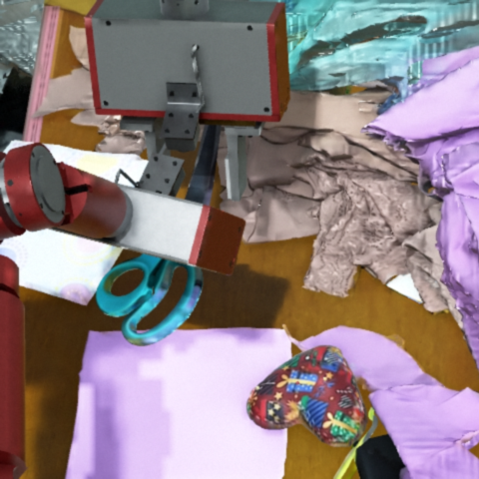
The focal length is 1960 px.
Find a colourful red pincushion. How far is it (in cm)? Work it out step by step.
Position in the image: (290, 402)
Opposite edges: (264, 378), (364, 404)
Apparent size = √((364 − 264)² + (404 − 378)²) = 103 px
True size ≈ 8.4 cm
Depth = focal length × true size / apparent size = 1960 × 8.4 / 103 = 159.8 cm
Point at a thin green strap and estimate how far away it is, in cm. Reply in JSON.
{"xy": [339, 472], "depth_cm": 153.7}
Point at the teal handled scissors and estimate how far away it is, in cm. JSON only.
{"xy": [158, 278], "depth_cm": 153.5}
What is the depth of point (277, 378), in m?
1.576
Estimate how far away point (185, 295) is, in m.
1.524
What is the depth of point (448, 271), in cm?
152.1
